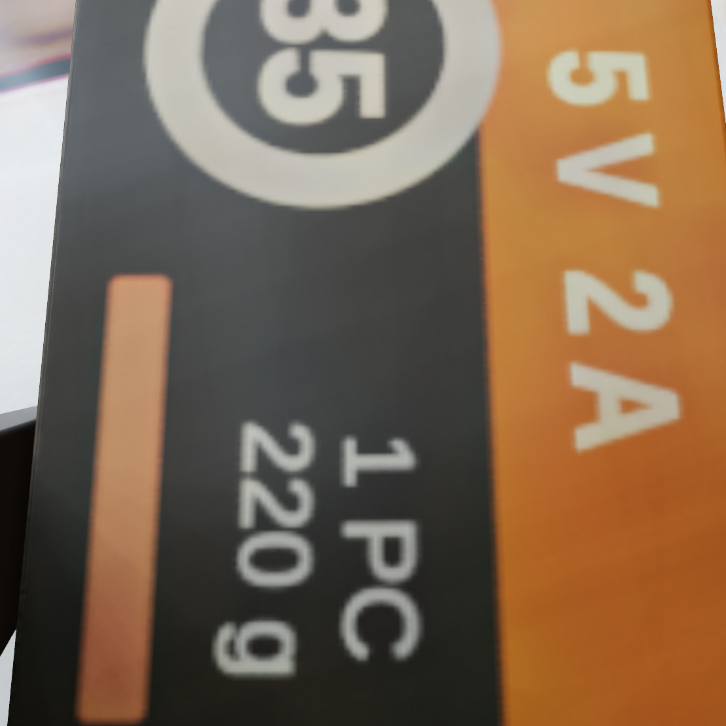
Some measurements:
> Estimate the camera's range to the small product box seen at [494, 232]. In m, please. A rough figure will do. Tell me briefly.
The depth is 0.09 meters.
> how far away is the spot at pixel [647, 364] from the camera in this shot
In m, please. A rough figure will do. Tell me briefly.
I'd estimate 0.08 meters.
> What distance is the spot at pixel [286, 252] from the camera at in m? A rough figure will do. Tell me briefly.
It's roughly 0.09 meters from the lens.
